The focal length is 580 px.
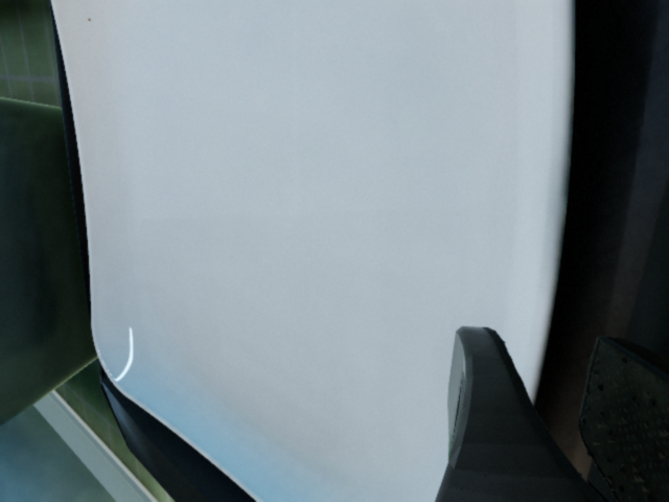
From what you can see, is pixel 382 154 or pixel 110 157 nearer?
pixel 382 154

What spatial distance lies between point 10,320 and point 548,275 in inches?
11.89

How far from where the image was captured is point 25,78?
374mm

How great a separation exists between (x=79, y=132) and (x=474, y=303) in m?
0.212

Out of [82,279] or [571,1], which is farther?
[82,279]

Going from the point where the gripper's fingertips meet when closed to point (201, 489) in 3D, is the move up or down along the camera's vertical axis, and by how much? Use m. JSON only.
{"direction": "down", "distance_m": 0.085}

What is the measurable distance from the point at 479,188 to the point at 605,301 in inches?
1.62

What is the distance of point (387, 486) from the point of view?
0.200 m

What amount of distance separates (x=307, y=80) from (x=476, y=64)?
6.1cm

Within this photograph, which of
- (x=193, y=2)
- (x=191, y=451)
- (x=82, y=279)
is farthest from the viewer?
(x=82, y=279)

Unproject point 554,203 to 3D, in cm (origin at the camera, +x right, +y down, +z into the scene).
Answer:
(4.6, -1.0, 12.1)

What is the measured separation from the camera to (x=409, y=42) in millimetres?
153

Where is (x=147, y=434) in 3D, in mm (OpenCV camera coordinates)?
(-95, 93, 294)

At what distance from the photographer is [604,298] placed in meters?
0.141

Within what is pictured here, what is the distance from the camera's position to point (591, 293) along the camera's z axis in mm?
143

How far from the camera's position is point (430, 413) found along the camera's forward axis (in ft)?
0.590

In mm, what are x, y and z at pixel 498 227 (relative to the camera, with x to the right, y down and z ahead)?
(41, -6, 146)

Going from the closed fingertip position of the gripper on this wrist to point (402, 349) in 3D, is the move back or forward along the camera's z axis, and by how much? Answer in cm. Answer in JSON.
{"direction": "forward", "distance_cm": 6.4}

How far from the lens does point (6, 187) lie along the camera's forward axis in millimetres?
309

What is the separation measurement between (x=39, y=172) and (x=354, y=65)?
231 mm

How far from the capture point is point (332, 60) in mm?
173

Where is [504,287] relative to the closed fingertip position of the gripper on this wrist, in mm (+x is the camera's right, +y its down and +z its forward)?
(1, -14, 29)

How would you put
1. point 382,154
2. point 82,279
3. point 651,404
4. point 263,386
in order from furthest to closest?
1. point 82,279
2. point 263,386
3. point 382,154
4. point 651,404

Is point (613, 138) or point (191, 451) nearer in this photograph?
point (613, 138)

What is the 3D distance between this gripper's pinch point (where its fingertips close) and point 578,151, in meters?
0.052

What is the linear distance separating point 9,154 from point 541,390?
287 mm

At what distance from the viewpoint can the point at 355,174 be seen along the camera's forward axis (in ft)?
0.584
